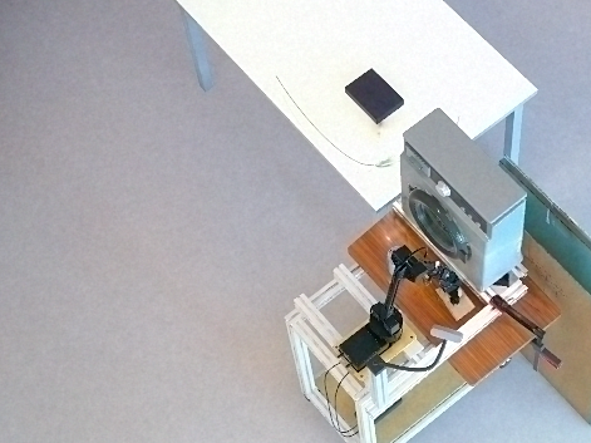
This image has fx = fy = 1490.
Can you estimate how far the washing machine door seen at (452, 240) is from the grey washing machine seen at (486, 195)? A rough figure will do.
0.3m
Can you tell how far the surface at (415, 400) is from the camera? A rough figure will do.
5.1m
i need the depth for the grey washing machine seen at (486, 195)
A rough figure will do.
4.2m
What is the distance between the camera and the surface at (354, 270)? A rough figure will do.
4.7m
